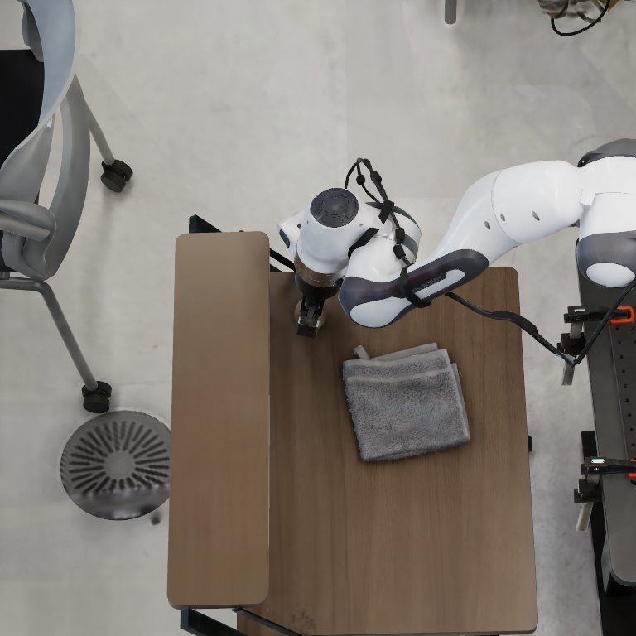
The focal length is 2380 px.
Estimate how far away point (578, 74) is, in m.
4.885
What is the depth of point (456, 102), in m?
4.859
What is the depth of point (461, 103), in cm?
485.7
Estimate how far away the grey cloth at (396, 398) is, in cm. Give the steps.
True size: about 18.0 cm
Endpoints: (350, 408), (461, 386)
Apparent size = sqrt((461 - 350)^2 + (408 - 386)^2) = 113 px
Depth = focal length * true size / apparent size = 2380 * 18.0 / 113 = 379.1 cm
